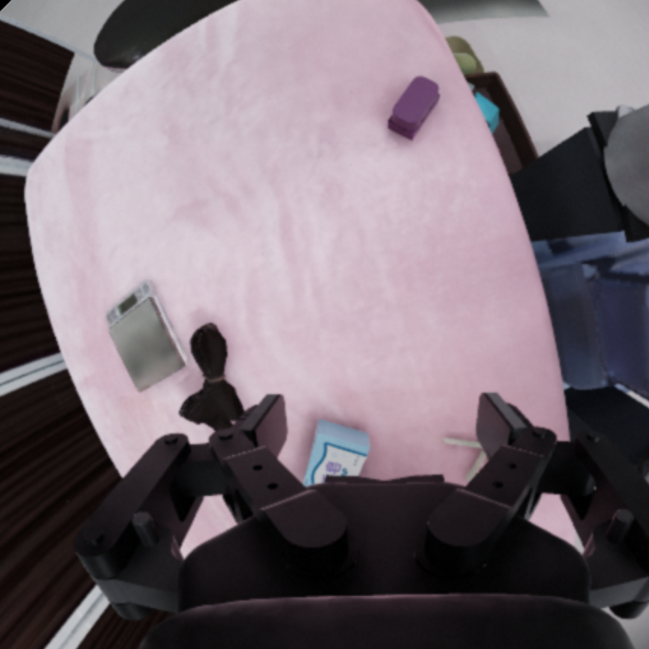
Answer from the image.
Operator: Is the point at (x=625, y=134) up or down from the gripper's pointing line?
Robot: Up.
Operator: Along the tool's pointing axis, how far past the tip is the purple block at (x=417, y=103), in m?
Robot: 0.185 m.
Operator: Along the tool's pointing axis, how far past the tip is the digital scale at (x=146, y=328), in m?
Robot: 0.215 m.
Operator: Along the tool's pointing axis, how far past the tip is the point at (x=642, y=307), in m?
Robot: 0.238 m.
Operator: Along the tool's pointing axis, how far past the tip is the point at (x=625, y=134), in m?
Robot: 0.177 m.
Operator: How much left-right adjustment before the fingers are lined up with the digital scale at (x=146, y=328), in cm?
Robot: Left by 29.4 cm.
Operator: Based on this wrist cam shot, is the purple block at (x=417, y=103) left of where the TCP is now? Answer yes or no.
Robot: No.
